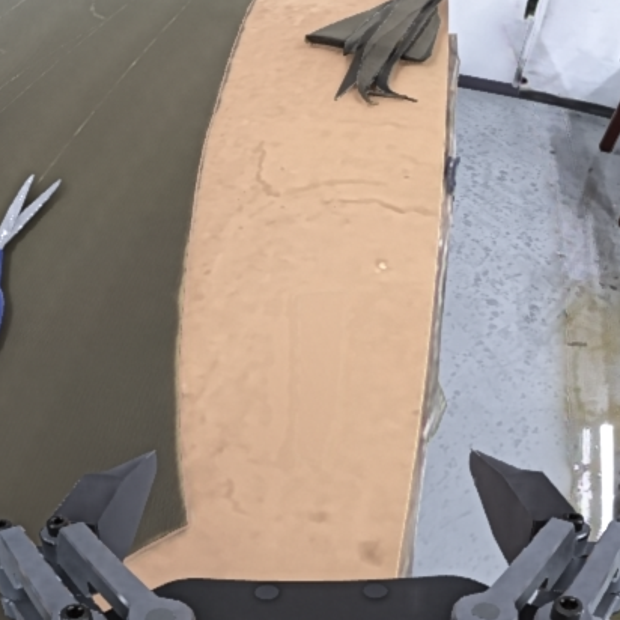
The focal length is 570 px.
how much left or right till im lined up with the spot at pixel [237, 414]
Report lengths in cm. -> Left by 4.0 cm
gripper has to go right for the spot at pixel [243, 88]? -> No
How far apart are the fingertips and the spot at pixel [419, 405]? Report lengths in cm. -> 14.3 cm
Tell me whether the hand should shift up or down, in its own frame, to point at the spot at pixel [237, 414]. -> Down
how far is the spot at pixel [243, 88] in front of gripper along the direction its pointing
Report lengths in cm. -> 36.4 cm
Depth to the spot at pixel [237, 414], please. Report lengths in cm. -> 31.5 cm
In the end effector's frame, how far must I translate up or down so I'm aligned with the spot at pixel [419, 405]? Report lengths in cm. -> Down by 3.3 cm
